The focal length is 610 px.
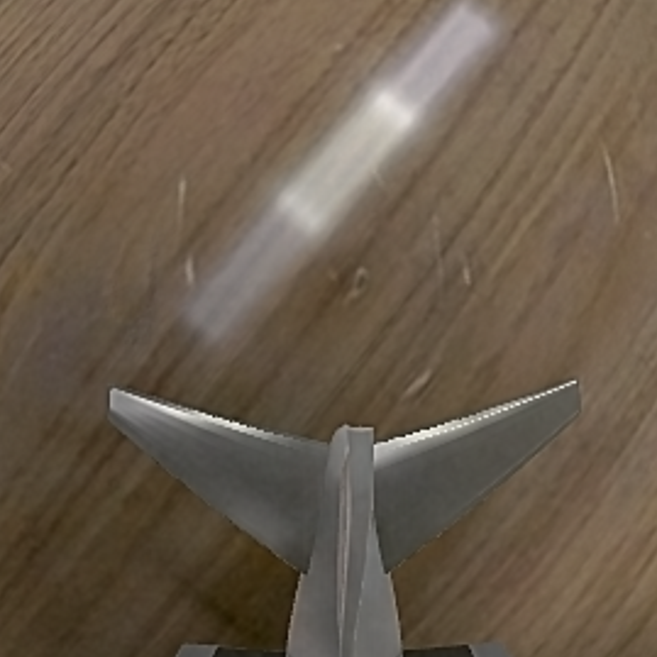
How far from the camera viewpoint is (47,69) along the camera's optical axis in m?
0.127

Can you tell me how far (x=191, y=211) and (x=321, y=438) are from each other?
55 mm

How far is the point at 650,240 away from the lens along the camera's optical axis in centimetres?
12.6

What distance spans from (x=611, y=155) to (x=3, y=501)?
163 mm

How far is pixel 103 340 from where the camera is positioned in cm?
12.5

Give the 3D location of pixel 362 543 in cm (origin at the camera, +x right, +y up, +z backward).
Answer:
(0.2, -1.5, -4.0)

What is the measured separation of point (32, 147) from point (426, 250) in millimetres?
94

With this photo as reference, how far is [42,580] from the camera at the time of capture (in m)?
0.123

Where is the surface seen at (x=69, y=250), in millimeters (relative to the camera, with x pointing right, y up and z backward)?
(-58, 17, -126)

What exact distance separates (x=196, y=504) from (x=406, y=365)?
5.3cm

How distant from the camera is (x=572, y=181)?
12.7 centimetres

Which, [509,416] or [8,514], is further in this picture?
[8,514]

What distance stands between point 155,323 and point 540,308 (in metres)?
0.083

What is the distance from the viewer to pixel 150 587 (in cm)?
12.3

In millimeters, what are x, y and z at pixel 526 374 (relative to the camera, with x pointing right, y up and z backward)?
(42, -10, -125)

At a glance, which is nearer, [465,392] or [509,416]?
[509,416]

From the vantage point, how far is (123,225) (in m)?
0.126

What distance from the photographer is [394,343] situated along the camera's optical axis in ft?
0.410

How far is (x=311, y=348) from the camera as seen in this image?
0.410 feet
